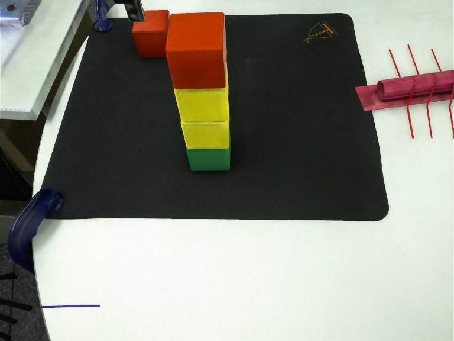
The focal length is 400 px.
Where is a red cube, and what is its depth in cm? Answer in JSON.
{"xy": [193, 60], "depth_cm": 34.7}
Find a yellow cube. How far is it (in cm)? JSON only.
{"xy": [214, 136], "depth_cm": 44.2}
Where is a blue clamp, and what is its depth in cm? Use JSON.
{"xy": [26, 216], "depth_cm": 45.1}
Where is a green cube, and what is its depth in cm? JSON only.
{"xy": [209, 163], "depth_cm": 49.2}
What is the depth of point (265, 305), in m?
0.421
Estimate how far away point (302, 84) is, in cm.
57.7
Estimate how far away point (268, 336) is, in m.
0.406
